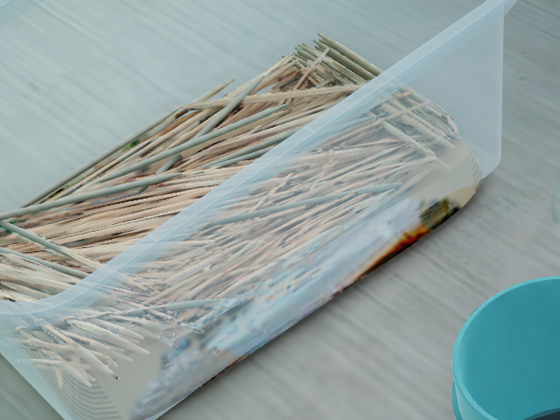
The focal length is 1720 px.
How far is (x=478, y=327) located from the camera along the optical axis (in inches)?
16.19

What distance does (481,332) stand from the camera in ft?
1.356

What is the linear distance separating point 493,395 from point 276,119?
0.138 meters

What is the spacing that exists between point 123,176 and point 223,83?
5.3 cm

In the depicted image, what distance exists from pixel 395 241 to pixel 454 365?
100 mm

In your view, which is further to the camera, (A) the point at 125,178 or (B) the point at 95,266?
(A) the point at 125,178

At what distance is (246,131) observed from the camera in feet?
1.743

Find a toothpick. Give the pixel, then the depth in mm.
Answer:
[157, 179], 516 mm

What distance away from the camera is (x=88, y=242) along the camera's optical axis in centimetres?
51.2

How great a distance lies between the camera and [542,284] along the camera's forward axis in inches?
16.25

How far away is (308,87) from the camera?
55.4 centimetres

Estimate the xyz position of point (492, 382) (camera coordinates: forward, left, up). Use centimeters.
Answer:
(42.8, -5.3, -4.3)

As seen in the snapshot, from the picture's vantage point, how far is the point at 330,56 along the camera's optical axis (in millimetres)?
561

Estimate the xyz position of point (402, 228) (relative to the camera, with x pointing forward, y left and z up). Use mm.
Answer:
(495, -35, -5)

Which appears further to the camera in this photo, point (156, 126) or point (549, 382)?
point (156, 126)

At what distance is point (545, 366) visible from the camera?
1.425 ft

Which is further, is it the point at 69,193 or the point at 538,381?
the point at 69,193

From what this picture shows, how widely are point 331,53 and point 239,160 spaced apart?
0.202 ft
